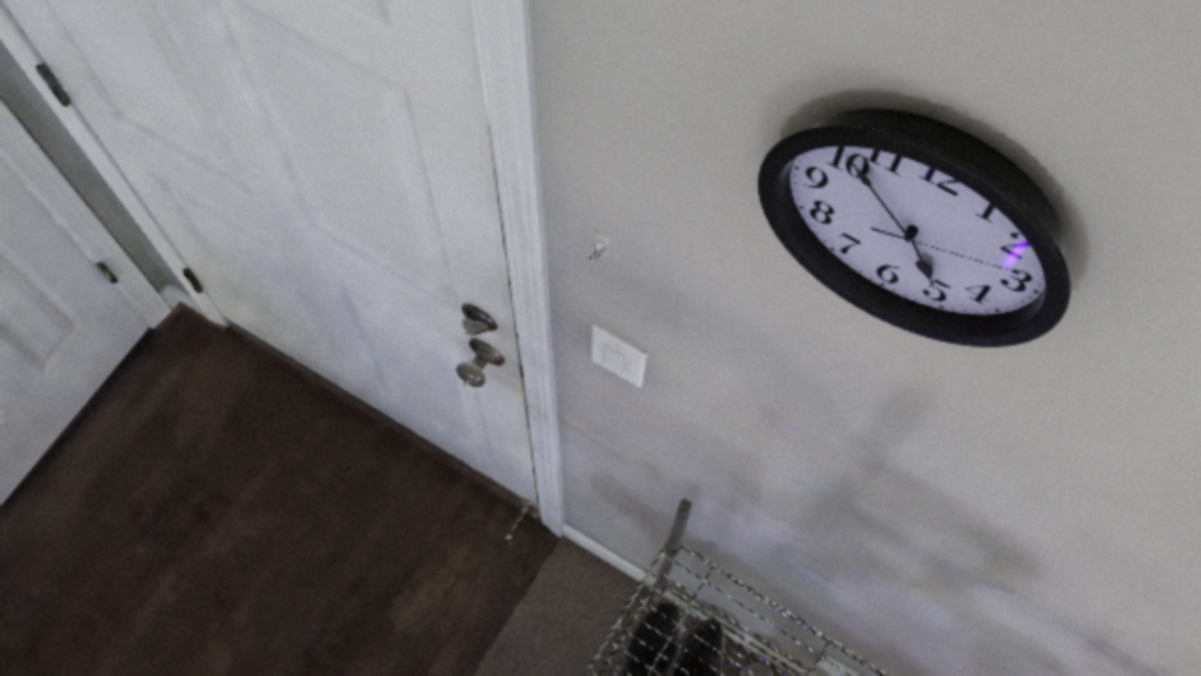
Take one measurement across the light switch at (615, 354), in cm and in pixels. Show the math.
Physical size: about 8.3 cm
Opposite edges: (591, 340), (645, 371)
Size in the image = sqrt((645 - 591)^2 + (371 - 340)^2) = 62 px
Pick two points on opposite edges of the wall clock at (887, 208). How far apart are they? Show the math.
Physical size: about 24.0 cm
Opposite edges: (771, 150), (1069, 299)
Size in the image = sqrt((1069 - 771)^2 + (299 - 150)^2) = 333 px
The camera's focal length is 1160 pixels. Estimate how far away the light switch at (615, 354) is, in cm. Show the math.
Depth = focal length * physical size / size in the image = 1160 * 8.3 / 62 = 155.3 cm
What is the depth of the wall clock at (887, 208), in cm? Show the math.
Depth = focal length * physical size / size in the image = 1160 * 24.0 / 333 = 83.6 cm
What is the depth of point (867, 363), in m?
1.168
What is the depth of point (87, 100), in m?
1.941
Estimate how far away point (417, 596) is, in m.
2.653
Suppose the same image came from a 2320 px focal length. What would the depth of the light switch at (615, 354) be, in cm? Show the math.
Depth = focal length * physical size / size in the image = 2320 * 8.3 / 62 = 310.6 cm
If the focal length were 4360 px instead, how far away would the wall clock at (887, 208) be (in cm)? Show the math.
Depth = focal length * physical size / size in the image = 4360 * 24.0 / 333 = 314.2 cm
